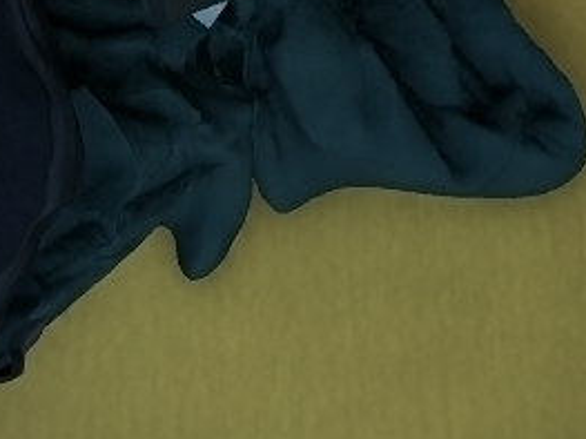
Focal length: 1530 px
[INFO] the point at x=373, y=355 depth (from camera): 80 centimeters
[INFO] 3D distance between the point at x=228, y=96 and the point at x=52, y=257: 12 centimeters
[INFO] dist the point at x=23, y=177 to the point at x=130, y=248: 13 centimeters
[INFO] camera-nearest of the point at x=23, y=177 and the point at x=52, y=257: the point at x=23, y=177
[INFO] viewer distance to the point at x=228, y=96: 76 centimeters
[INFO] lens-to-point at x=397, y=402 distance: 80 centimeters
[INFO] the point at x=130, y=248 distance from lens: 74 centimeters
